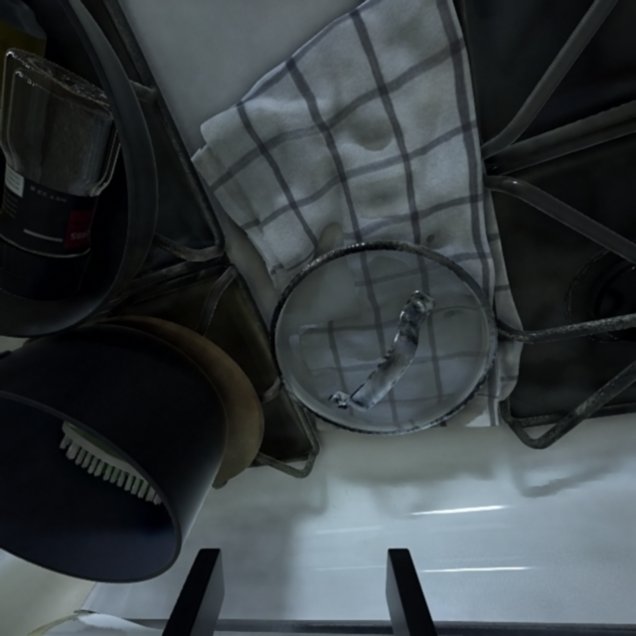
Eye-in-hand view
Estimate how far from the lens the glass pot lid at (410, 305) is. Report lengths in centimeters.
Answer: ~19.0 centimeters
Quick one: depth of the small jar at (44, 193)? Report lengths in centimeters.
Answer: ~14.1 centimeters
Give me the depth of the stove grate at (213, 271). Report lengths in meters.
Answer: ~0.228 meters
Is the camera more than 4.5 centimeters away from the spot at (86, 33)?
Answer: Yes
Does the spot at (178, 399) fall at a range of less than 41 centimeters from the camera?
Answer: Yes
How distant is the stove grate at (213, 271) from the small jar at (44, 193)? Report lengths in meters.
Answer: ~0.104 meters
